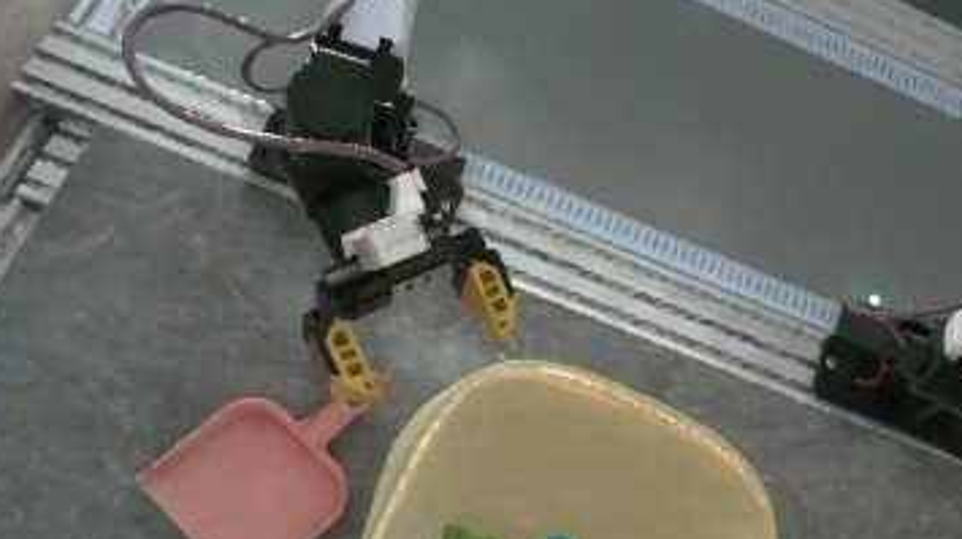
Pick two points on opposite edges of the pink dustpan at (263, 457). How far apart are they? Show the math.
Real span ≈ 13.5 cm
Opposite edges: (219, 410), (329, 525)
Span in the image = √((329 - 219)² + (525 - 410)²) = 159 px
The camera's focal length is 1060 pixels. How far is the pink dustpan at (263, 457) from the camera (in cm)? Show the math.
Distance from the camera = focal length × real span / span in the image = 1060 × 13.5 / 159 = 90.0 cm
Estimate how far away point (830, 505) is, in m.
1.071
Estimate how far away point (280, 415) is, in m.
0.920
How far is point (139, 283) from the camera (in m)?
0.954
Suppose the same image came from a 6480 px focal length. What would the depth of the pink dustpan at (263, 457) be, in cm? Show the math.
Distance from the camera = focal length × real span / span in the image = 6480 × 13.5 / 159 = 550.2 cm
